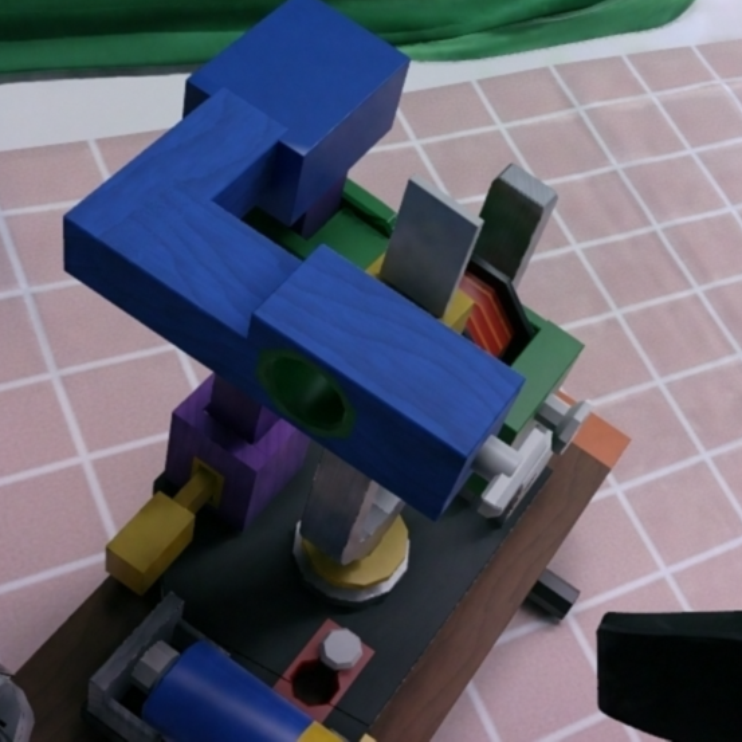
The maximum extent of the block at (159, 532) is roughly 4 centimetres.
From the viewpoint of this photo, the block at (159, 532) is 36 centimetres away.
